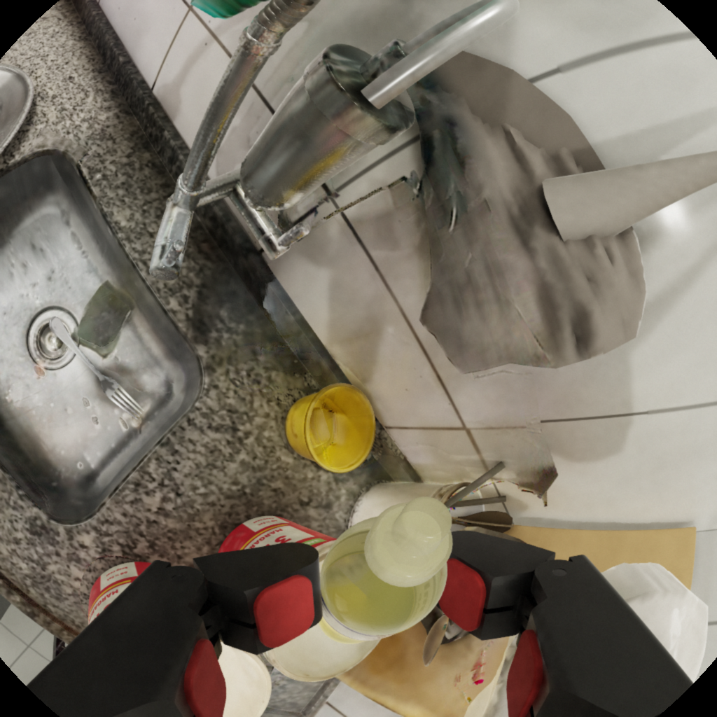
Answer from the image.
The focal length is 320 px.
Query: Which is farther from the spot the photo was taken from, the silver fork @ (60,332) or the grey hanging cloth @ (524,208)? Format: JSON
Result: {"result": "silver fork"}
Query: If I drew a straight line from the silver fork @ (60,332) to the surface at (26,405), how long would it be (centimetres)? Roughly is fine. Format: JSON
Result: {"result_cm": 12}
Query: How far off is the yellow plastic cup @ (350,450) from whoever took this picture (centimetres)? Roughly is fine. Format: JSON
Result: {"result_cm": 46}
Query: What's the z-distance of the surface at (646,582) from the camera (centimetres)? Roughly is fine. Format: JSON
Result: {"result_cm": 10}
